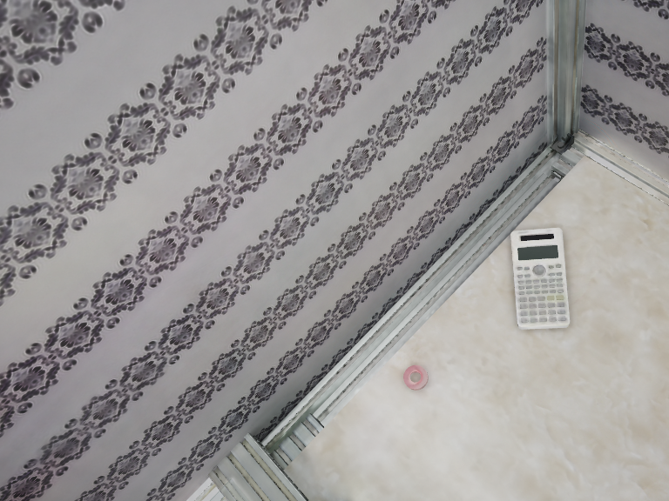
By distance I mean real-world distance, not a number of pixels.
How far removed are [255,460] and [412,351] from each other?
0.295 metres

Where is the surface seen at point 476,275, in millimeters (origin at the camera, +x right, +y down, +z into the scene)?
(224, 39, 1092)

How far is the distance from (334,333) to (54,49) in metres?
0.687

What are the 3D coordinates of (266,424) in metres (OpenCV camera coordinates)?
(-0.110, 0.280, 1.111)

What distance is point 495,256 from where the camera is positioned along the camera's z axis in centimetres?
109.7

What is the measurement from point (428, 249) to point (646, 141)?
0.373 m

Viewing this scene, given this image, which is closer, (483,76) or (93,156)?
(93,156)

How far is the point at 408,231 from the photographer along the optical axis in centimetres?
104.9

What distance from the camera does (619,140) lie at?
110.8 cm

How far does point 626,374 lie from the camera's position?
0.968 m

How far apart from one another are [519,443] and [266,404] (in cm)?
38.1

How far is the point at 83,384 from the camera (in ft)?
2.406

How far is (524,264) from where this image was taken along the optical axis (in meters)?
1.064

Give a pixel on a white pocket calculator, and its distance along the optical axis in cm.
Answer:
(532, 277), 105.2 cm

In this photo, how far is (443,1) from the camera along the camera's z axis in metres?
0.763

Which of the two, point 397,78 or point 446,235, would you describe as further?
point 446,235

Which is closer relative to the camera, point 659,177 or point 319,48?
point 319,48

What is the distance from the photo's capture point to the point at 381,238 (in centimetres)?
100.2

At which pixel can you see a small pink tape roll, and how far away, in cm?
(423, 383), 103.3 cm
